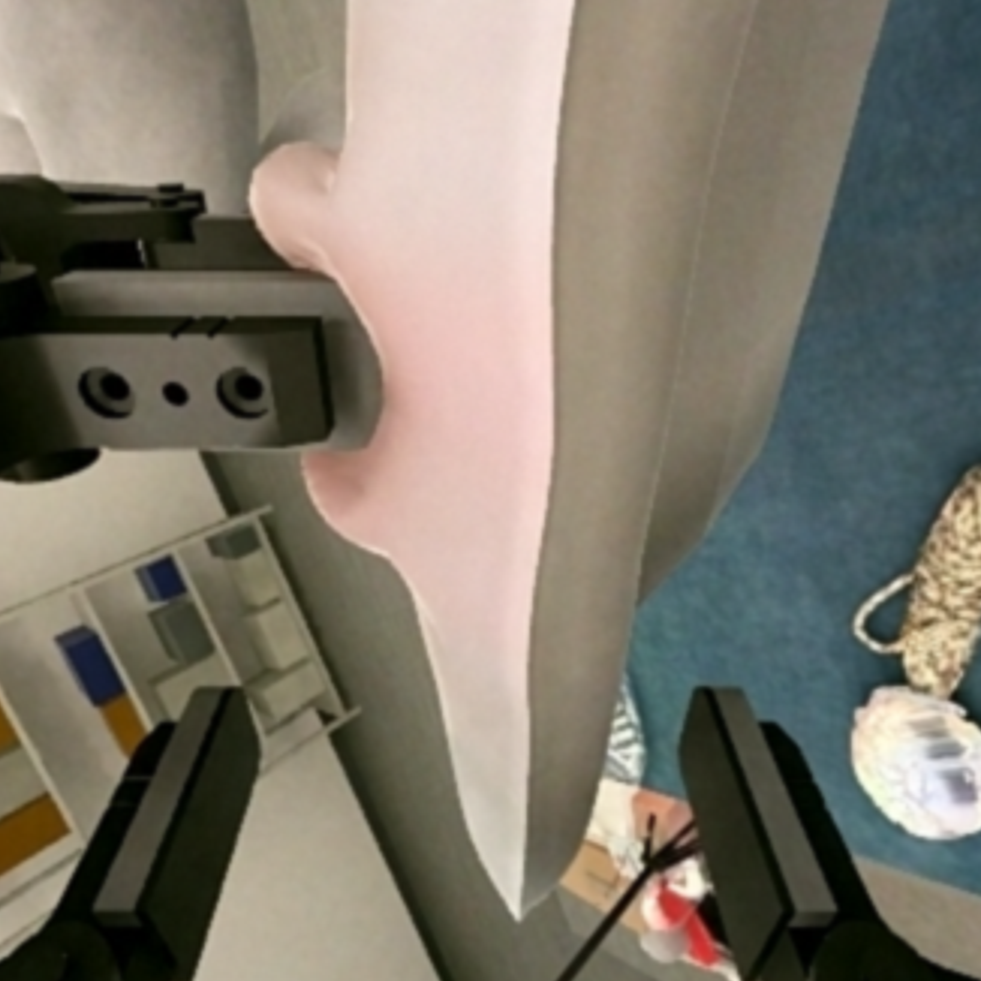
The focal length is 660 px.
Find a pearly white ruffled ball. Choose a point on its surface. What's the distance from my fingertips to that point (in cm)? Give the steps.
Where the fingertips would meet: at (469, 709), depth ≈ 11.8 cm
Pearly white ruffled ball: at (931, 792), depth ≈ 47.5 cm
Ahead = object depth − fingertip depth = 47.5 − 11.8 = 35.7 cm
Right of the fingertips ≈ 32.8 cm
Down from the fingertips ≈ 16.1 cm
Distance = √(ahead² + right² + down²) = √(35.7² + 32.8² + 16.1²) = 51.1 cm
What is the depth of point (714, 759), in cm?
10.2
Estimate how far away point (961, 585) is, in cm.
44.0
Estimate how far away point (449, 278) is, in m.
0.060
